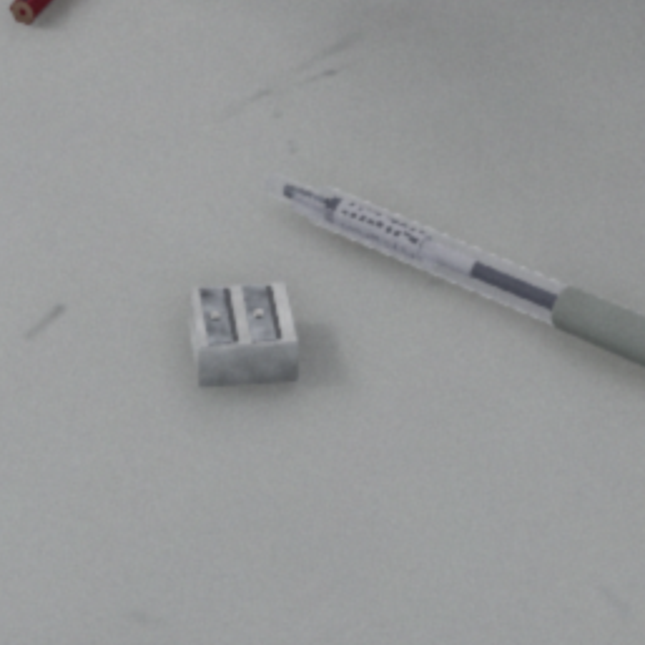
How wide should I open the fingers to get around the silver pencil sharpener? roughly 0.026 m
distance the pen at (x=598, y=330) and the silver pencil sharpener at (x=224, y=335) It comes to 0.094 m.
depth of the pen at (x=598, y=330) Depth: 0.815 m.
